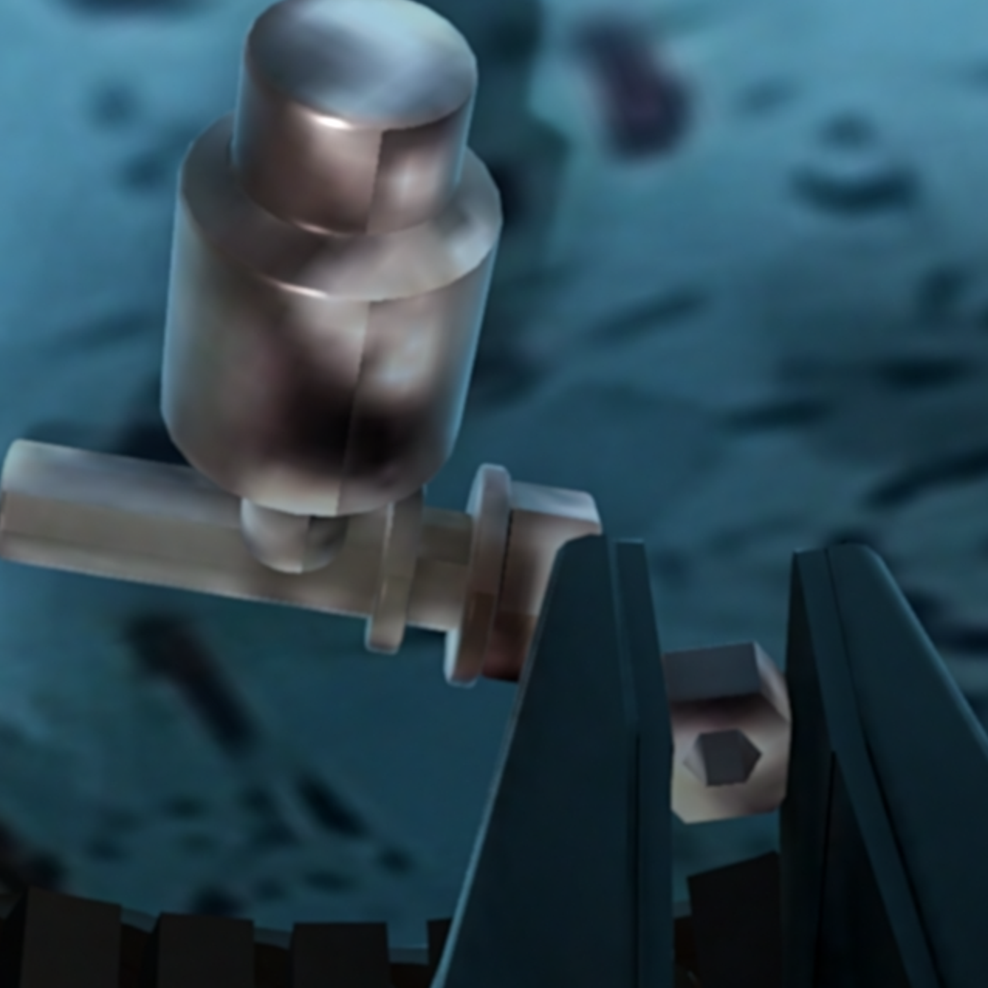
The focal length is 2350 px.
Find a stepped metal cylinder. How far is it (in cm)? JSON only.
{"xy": [384, 208], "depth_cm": 8.0}
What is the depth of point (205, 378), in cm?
8.5
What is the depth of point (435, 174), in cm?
8.0
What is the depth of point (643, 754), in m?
0.08
